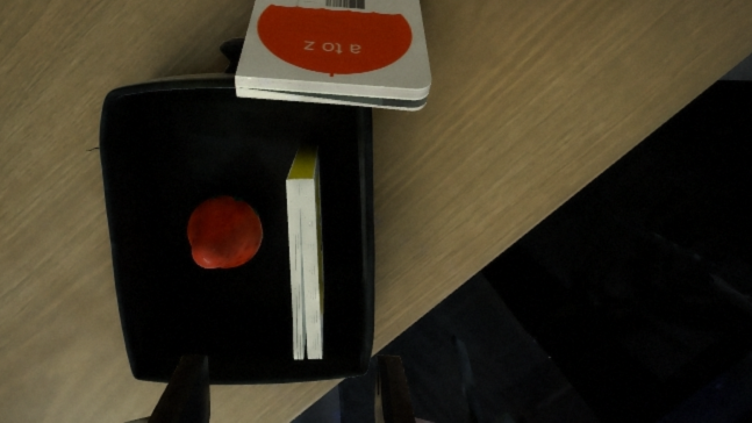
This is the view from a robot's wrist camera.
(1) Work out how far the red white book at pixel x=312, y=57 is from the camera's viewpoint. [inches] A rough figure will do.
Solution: 10 inches
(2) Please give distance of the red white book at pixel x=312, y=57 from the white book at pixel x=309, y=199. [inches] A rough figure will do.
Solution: 3 inches
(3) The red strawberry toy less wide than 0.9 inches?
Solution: no
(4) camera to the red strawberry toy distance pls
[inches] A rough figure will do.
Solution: 11 inches
